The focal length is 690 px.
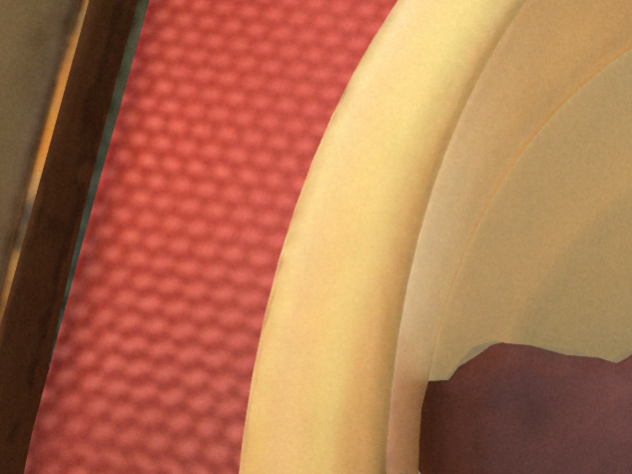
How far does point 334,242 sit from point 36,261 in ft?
0.50

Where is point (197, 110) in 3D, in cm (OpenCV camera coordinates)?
(-4.4, -4.7, 25.4)

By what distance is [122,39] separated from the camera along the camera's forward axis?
0.26m

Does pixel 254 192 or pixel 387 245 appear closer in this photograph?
pixel 387 245

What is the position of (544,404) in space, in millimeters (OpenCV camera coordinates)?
(49, 36, 147)

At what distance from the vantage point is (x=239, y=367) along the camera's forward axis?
23.0 centimetres

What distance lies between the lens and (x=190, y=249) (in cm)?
24.1

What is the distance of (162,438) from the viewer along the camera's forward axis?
0.737ft

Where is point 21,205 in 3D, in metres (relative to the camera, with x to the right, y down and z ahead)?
(-0.094, -0.010, 0.221)

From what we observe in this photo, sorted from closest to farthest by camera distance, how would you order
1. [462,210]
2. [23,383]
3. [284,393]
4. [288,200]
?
[284,393] → [462,210] → [23,383] → [288,200]

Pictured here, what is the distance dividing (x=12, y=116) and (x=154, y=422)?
0.367 ft

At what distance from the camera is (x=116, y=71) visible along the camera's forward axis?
25.9 cm

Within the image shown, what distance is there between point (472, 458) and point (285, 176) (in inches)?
5.17

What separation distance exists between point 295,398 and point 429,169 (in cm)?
4.2

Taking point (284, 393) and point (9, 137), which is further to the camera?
point (9, 137)

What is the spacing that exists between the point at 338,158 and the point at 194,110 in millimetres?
158

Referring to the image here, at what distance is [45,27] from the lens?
0.24 metres

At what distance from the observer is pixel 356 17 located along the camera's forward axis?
26.3 cm

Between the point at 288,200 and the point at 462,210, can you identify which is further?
the point at 288,200

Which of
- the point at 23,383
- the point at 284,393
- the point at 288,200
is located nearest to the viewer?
the point at 284,393

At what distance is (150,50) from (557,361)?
186 millimetres

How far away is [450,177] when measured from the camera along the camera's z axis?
0.13 m

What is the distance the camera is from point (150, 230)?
0.24 metres
